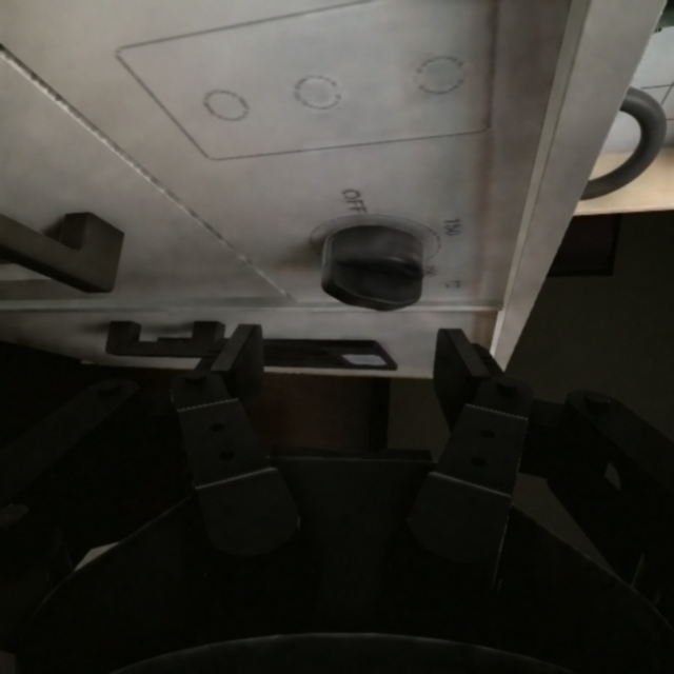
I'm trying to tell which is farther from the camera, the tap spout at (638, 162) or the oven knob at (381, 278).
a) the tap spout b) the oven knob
a) the tap spout
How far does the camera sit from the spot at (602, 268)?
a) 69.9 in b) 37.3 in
a) 69.9 in
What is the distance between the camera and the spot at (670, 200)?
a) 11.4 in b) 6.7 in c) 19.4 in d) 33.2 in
c) 19.4 in
